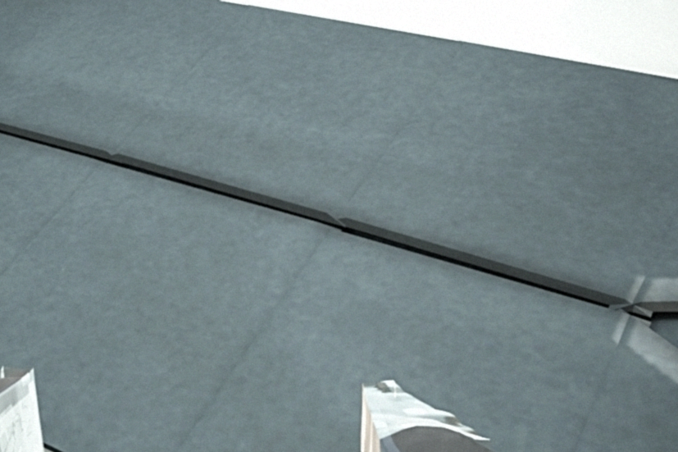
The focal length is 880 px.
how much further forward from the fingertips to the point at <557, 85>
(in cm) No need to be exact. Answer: About 18 cm, forward only.
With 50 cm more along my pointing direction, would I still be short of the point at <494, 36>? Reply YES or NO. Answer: NO.
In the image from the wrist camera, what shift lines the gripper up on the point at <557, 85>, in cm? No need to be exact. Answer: The move is 8 cm to the right and 2 cm up.
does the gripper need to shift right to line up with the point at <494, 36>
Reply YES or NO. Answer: YES.
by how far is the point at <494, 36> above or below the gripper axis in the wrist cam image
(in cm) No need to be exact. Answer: Roughly 3 cm up.
